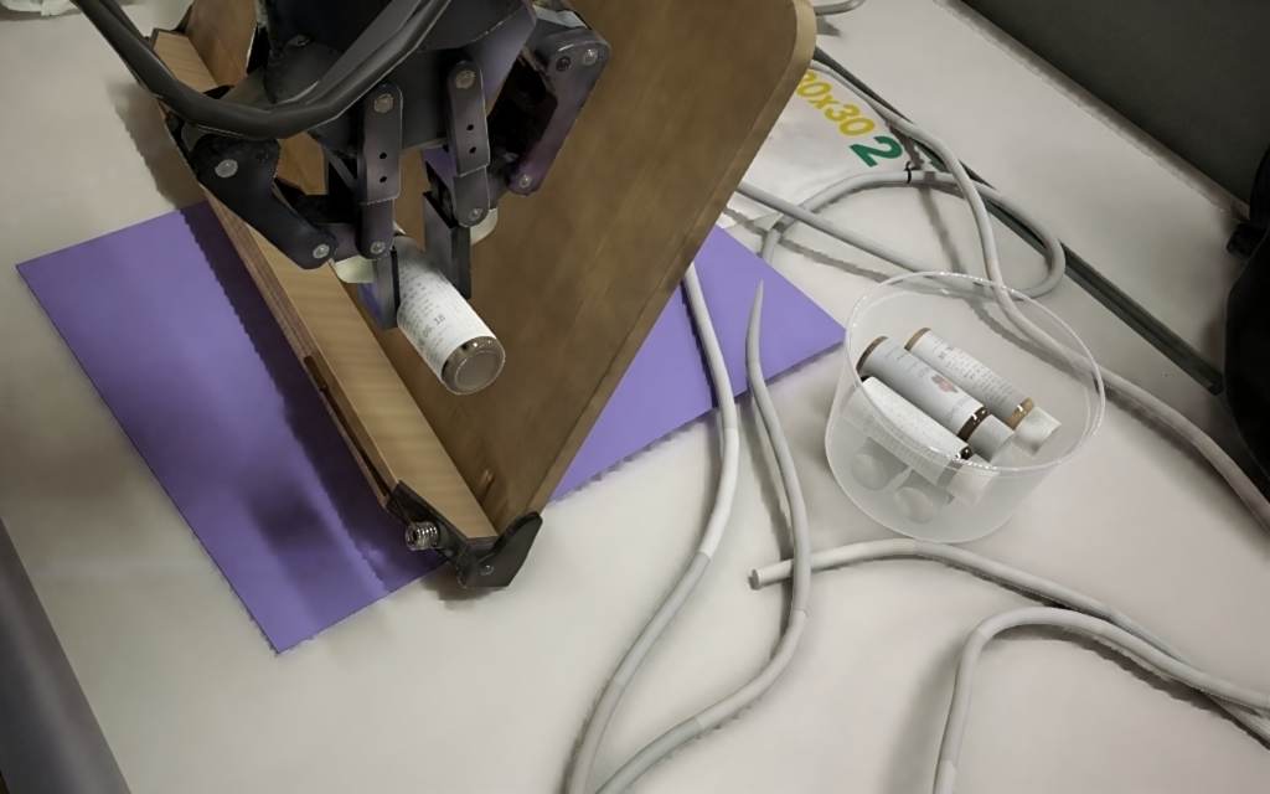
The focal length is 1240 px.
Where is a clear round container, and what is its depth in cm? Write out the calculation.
Pixel: (863, 437)
Edges: (941, 542), (991, 281)
Apparent span = √((991 - 941)² + (542 - 281)²) = 266 px
True span ≈ 12.9 cm
Distance from the camera = focal length × true span / apparent span = 1240 × 12.9 / 266 = 60.1 cm
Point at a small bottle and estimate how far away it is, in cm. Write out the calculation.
Pixel: (461, 339)
Edges: (404, 334), (456, 291)
Apparent span = √((456 - 404)² + (334 - 291)²) = 67 px
True span ≈ 2.3 cm
Distance from the camera = focal length × true span / apparent span = 1240 × 2.3 / 67 = 42.6 cm
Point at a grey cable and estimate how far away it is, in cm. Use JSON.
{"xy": [728, 706], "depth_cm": 49.0}
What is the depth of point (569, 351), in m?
0.471
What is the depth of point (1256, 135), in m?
0.783
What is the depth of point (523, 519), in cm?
49.6
